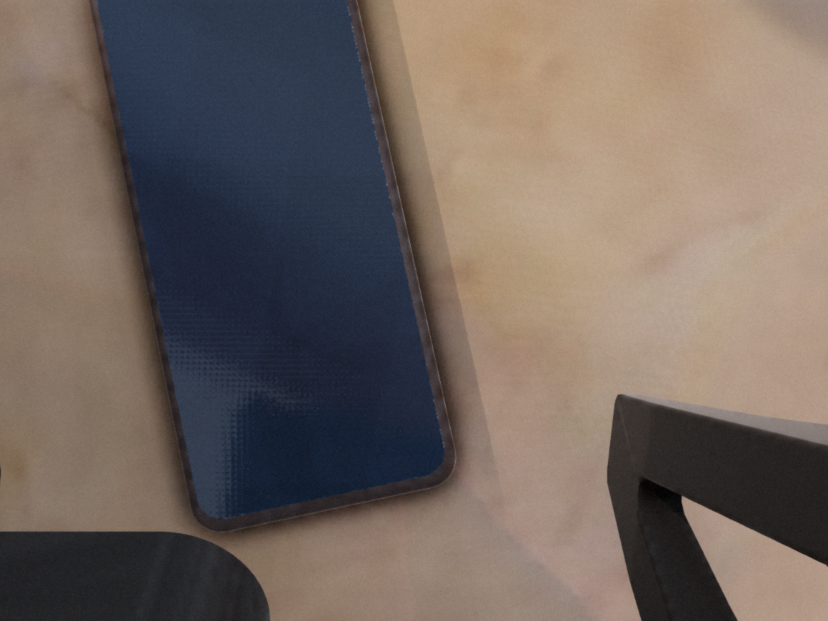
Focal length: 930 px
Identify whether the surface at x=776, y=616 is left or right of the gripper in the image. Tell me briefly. Right!
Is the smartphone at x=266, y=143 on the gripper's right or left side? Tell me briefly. Easy: left.
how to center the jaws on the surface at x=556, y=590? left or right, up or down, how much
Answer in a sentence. Move 0.064 m right and 0.107 m down to align with the surface at x=556, y=590.
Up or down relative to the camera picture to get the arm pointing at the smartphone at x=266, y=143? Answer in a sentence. Move up in the image.
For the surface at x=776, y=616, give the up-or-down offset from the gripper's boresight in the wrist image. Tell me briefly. Approximately 0.113 m down.
